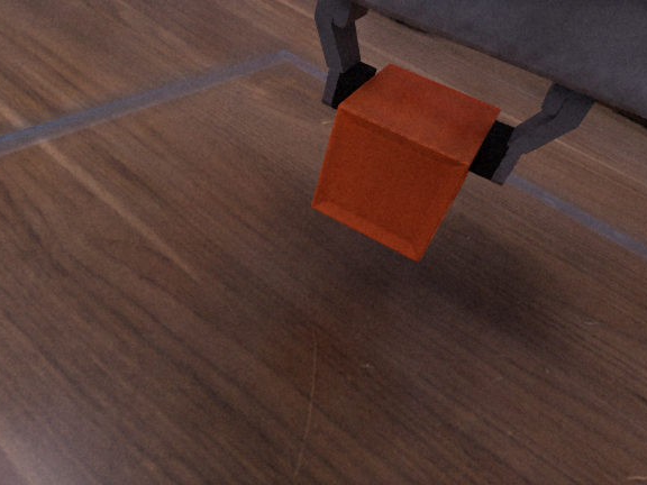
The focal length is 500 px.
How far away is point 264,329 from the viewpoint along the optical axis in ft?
0.78

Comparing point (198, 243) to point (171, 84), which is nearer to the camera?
point (198, 243)

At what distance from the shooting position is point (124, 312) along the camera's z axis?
22.7cm

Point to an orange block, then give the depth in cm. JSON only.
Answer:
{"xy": [376, 153], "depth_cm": 19.8}

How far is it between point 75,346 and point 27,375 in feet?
0.07

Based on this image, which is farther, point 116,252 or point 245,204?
point 245,204

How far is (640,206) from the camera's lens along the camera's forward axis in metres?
0.41

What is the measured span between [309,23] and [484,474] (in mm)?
464

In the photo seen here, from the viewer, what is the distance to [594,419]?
248mm

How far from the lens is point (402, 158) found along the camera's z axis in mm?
194

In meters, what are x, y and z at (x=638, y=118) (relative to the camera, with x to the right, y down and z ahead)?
(0.323, -0.128, 0.538)

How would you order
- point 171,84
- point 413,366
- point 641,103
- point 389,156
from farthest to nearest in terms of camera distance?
1. point 171,84
2. point 413,366
3. point 389,156
4. point 641,103

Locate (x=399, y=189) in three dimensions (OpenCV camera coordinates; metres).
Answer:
(0.030, -0.021, 0.202)

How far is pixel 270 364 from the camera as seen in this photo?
0.742 feet

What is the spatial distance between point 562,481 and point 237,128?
281mm

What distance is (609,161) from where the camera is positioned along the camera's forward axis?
0.45 meters

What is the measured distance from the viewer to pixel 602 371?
0.27 m

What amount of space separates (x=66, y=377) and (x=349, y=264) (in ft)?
0.50
